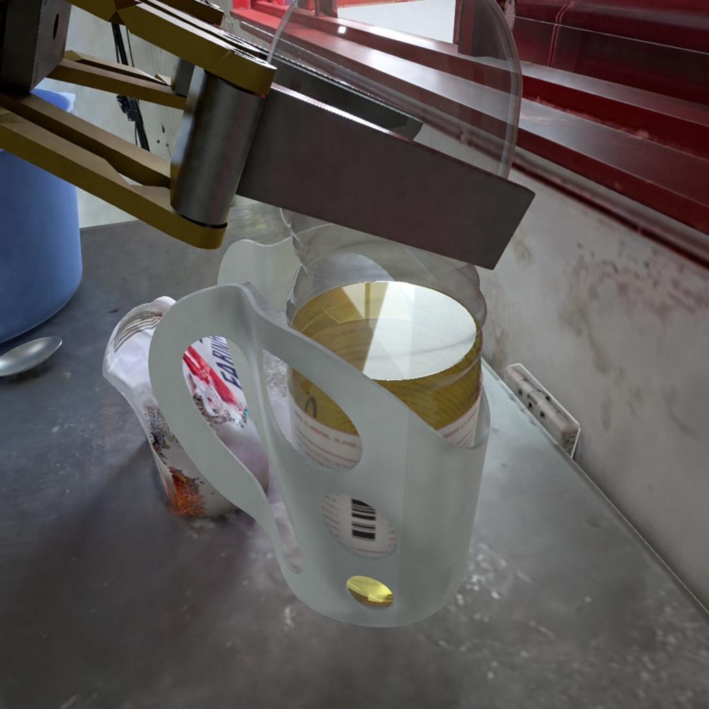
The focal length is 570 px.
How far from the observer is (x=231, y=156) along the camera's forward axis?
0.302ft

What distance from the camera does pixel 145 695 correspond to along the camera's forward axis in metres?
0.278

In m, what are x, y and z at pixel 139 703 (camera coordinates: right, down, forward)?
(-0.104, 0.168, 0.275)

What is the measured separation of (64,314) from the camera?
56.7 cm

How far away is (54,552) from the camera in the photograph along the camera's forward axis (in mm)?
344

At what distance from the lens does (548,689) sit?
0.276 meters

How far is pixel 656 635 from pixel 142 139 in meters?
1.714

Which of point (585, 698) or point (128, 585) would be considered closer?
point (585, 698)

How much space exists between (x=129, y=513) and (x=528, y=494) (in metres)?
0.259

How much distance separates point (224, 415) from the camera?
31.6cm

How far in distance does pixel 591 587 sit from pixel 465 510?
0.151m

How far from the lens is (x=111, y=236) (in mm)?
716

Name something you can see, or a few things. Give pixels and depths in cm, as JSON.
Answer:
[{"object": "spoon", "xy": [14, 359], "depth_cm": 49.8}, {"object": "black tripod ring light", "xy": [133, 105], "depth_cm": 156.4}, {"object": "white wall socket", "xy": [540, 410], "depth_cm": 42.4}]

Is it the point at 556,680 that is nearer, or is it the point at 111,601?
the point at 556,680

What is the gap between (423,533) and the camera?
0.210 m

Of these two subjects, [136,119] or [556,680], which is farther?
[136,119]

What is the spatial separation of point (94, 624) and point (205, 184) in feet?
0.981

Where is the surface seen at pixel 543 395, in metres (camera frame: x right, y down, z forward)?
(0.143, 0.031, 0.430)
